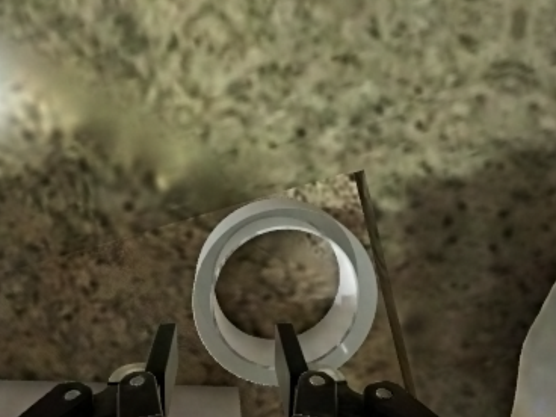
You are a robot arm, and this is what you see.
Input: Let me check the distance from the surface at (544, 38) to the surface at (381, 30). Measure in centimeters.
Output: 9.2 cm
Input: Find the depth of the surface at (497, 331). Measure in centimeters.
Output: 26.7 cm
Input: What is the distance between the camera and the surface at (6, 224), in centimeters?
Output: 20.4 cm
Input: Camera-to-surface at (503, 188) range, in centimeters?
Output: 25.0 cm
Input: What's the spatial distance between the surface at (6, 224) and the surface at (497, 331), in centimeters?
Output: 30.5 cm
